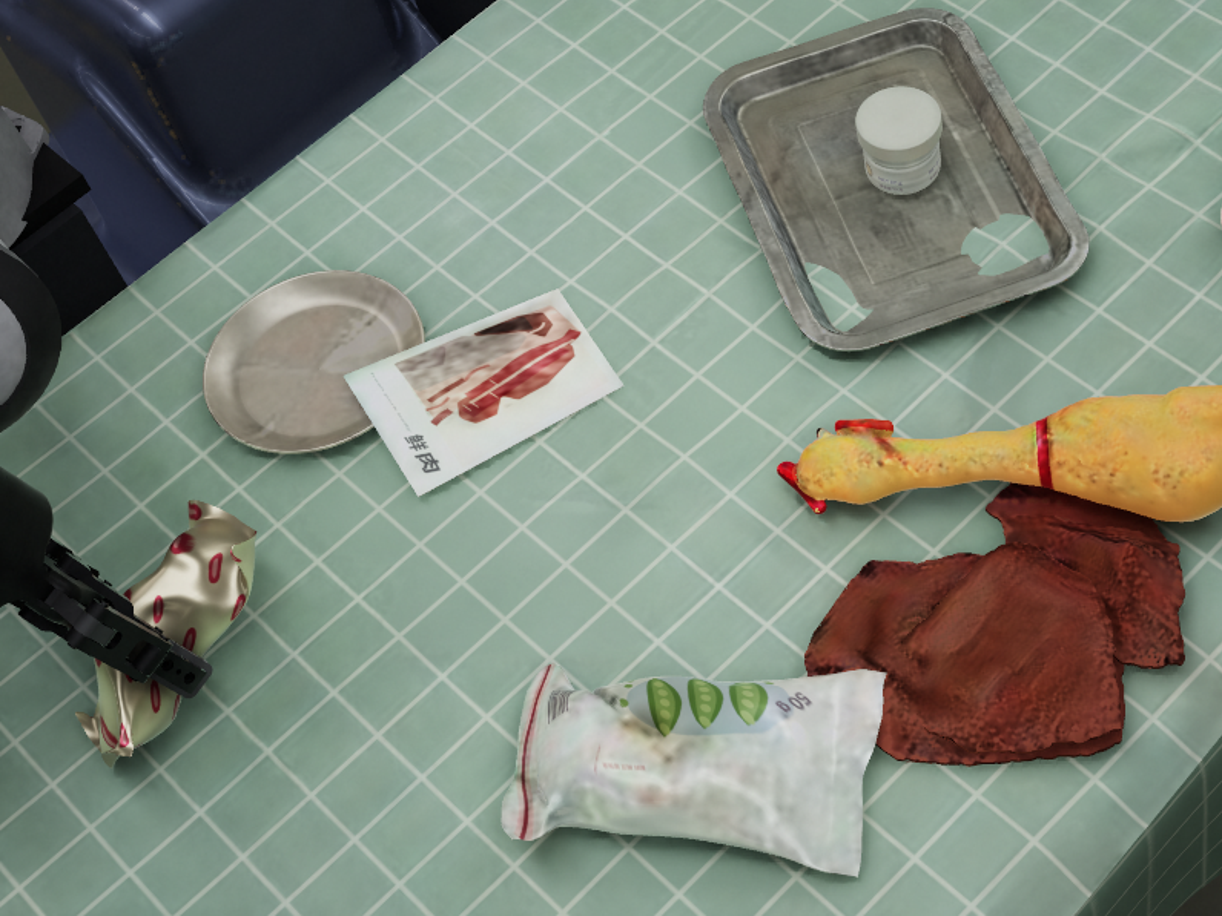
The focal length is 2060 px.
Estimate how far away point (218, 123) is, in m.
1.516
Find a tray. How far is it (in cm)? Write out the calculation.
Pixel: (806, 121)
Edge pixels: (755, 235), (1023, 120)
Size in the image = √((1023 − 755)² + (235 − 120)²) = 292 px
Real size ≈ 18.7 cm
Depth = focal length × real size / size in the image = 2060 × 18.7 / 292 = 131.9 cm
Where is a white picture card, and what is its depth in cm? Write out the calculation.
Pixel: (524, 392)
Edge pixels: (380, 436), (584, 326)
Size in the image = √((584 − 380)² + (436 − 326)²) = 232 px
Real size ≈ 14.1 cm
Depth = focal length × real size / size in the image = 2060 × 14.1 / 232 = 125.2 cm
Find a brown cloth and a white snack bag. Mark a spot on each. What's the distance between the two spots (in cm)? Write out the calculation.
Brown cloth: at (1030, 602), depth ≈ 110.4 cm
White snack bag: at (581, 744), depth ≈ 105.8 cm
Offset across the image ≈ 24.7 cm
Depth offset = 110.4 − 105.8 = 4.6 cm
Total distance = √(offset across the image² + depth offset²) = √(24.7² + 4.6²) = 25.1 cm
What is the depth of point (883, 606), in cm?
112.0
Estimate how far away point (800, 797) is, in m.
1.046
